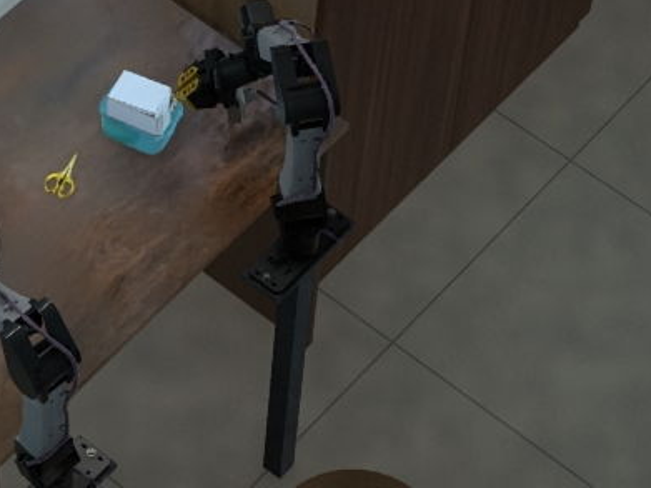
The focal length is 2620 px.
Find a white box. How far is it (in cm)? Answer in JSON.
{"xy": [142, 100], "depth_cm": 450.1}
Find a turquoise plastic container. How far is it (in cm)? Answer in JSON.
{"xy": [112, 129], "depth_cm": 455.1}
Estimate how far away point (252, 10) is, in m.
4.436
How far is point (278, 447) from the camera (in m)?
4.921
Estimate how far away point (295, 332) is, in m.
4.597
